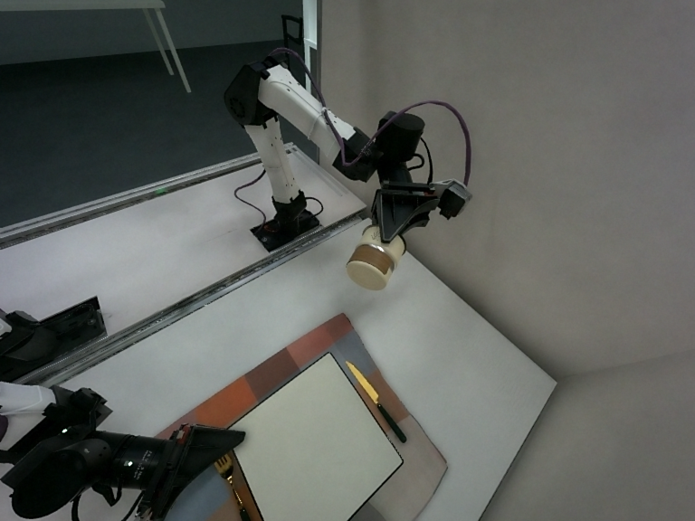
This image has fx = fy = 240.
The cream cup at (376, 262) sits 13.2 inches from the camera.
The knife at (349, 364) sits 22.3 inches from the camera.
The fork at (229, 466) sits 17.4 inches from the camera.
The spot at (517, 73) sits 15.7 inches from the camera.
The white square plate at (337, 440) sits 16.2 inches from the camera.
